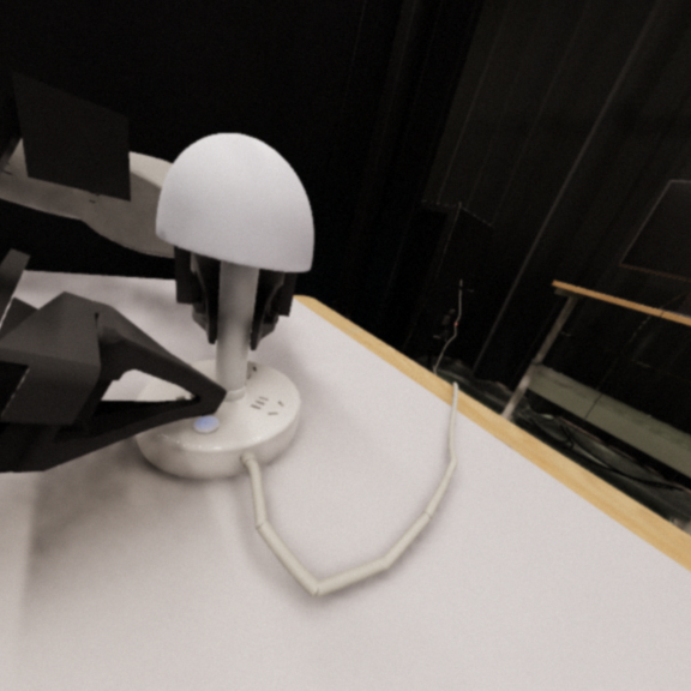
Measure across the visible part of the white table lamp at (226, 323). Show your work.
Physical span ≈ 19.7 cm
Opposite edges: (212, 478), (245, 135)
Span in pixels = √((245 − 212)² + (478 − 135)²) = 345 px
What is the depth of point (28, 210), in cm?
81.0
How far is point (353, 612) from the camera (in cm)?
13.5
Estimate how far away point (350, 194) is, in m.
1.436
